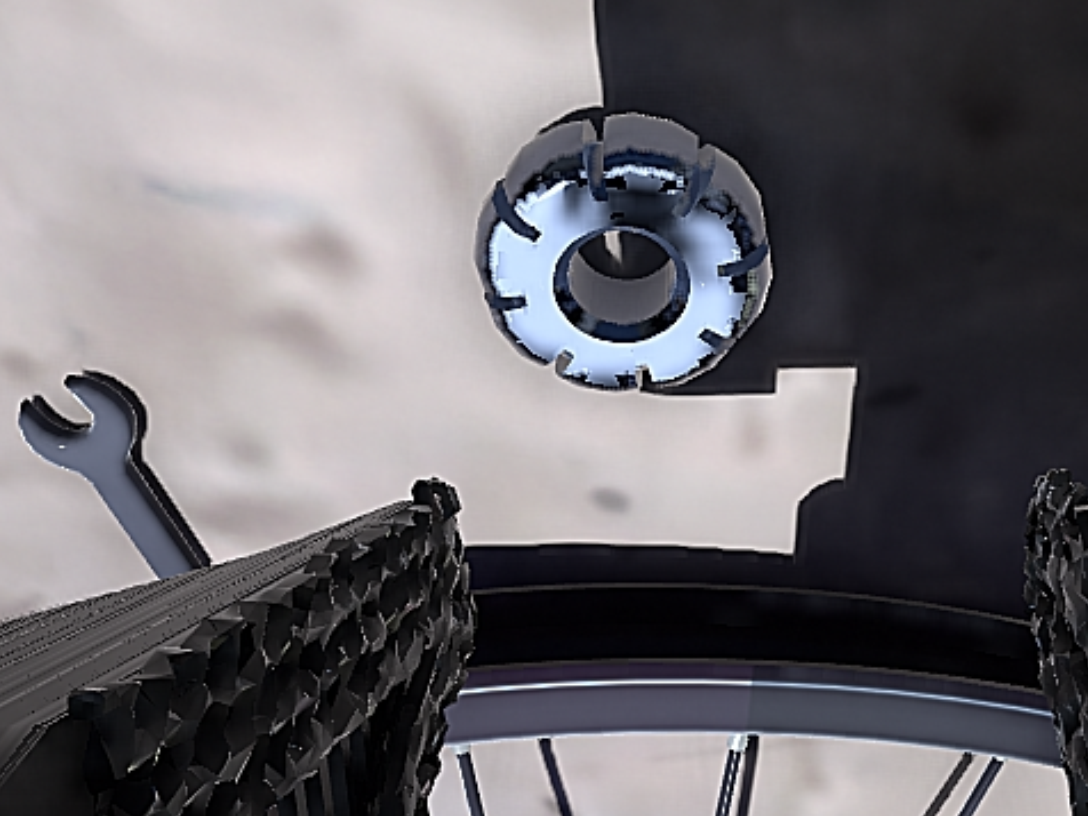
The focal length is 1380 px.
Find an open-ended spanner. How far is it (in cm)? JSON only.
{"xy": [131, 506], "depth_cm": 21.1}
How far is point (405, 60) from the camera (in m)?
0.181
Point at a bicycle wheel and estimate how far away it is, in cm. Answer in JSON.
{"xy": [920, 675], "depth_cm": 20.8}
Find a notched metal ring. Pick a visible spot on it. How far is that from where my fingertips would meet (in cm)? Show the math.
Where the fingertips would meet: at (752, 550), depth: about 13.9 cm
Notched metal ring: at (707, 188), depth: about 17.5 cm
Ahead = object depth - fingertip depth = 17.5 - 13.9 = 3.6 cm
Right of the fingertips: about -0.6 cm
Down from the fingertips: about -3.8 cm
Straight-line distance = sqrt(ahead^2 + right^2 + down^2) = sqrt(3.6^2 + (-0.6)^2 + (-3.8)^2) = 5.3 cm
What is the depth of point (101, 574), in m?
0.224
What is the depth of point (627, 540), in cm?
22.4
